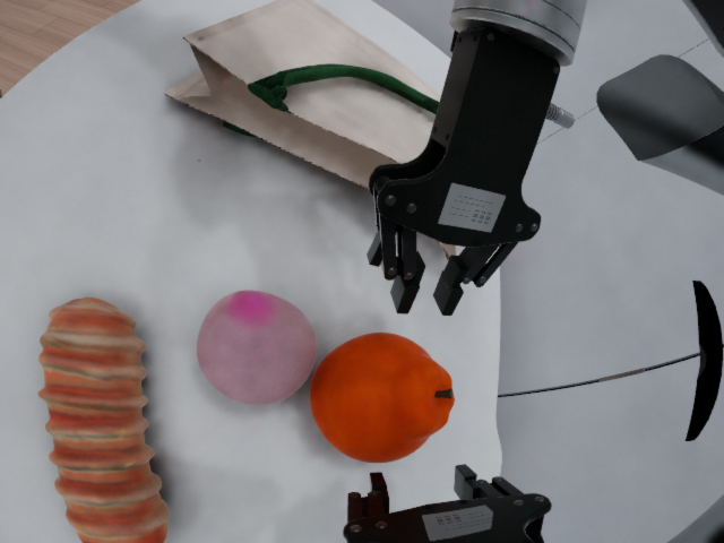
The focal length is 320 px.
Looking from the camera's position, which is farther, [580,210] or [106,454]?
[580,210]

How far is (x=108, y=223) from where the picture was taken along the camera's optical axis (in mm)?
163

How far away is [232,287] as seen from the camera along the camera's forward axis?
0.202 m

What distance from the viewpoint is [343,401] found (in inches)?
6.34

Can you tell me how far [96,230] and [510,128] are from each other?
24.1 centimetres

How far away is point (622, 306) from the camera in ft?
0.822

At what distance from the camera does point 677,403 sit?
161 millimetres

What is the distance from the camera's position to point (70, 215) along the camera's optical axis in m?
0.148

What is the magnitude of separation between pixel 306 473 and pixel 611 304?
32.4 cm

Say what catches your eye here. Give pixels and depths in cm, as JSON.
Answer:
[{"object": "beige handbag", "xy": [335, 74], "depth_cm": 23.8}, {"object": "pink round toy", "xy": [240, 352], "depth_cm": 13.7}, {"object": "red orange round fruit", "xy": [371, 408], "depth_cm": 15.7}, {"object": "orange striped bread", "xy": [100, 431], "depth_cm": 9.8}]

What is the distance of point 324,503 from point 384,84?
1.211 ft

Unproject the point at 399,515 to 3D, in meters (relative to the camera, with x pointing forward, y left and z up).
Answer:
(0.106, -0.016, -0.101)

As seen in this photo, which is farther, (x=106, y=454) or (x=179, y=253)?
(x=179, y=253)

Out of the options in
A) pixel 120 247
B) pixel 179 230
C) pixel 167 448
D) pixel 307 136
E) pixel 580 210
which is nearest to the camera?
pixel 167 448

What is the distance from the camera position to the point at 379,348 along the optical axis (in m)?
0.177

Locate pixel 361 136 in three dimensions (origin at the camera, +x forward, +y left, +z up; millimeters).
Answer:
(231, 0, 104)

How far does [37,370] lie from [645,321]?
0.474 meters

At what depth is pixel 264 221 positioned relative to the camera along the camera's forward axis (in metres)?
0.231
